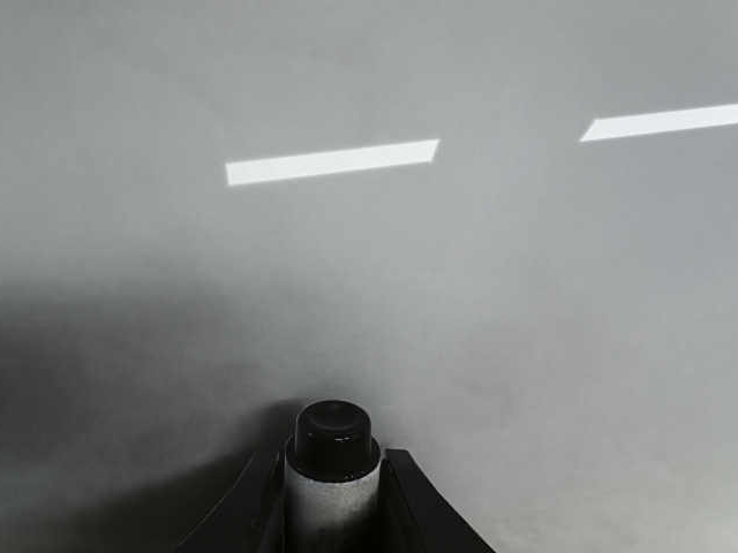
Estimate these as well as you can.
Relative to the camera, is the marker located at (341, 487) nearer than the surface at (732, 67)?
yes
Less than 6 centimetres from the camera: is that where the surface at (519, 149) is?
no
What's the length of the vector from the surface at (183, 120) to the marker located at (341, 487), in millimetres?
approx 64 millimetres
